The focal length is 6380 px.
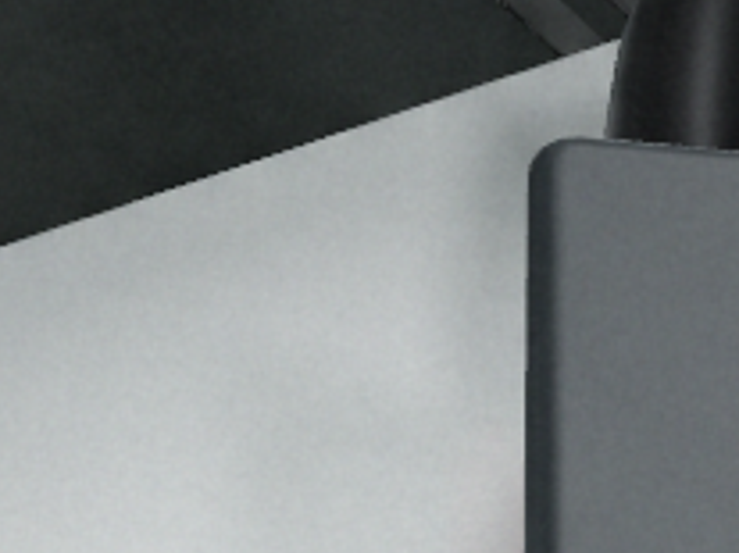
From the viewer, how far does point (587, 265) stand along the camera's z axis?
0.537 meters

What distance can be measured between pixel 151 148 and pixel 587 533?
1145mm

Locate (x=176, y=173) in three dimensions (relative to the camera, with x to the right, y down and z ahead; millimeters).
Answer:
(-50, -27, 1639)

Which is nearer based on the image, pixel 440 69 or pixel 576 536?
pixel 576 536

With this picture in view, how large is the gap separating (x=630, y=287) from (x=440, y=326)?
54 mm

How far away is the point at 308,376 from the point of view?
58.0 cm

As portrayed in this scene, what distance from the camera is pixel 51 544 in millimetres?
561

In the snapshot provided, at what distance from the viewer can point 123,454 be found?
0.571m

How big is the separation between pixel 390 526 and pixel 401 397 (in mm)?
19

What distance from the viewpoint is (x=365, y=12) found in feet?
5.568

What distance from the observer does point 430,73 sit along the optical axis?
1673 millimetres

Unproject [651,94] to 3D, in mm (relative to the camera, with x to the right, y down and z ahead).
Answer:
(26, -17, 579)

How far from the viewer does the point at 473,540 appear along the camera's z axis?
1.836ft

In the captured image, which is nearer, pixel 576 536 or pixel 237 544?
pixel 576 536

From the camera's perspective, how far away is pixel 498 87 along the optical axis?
617 mm

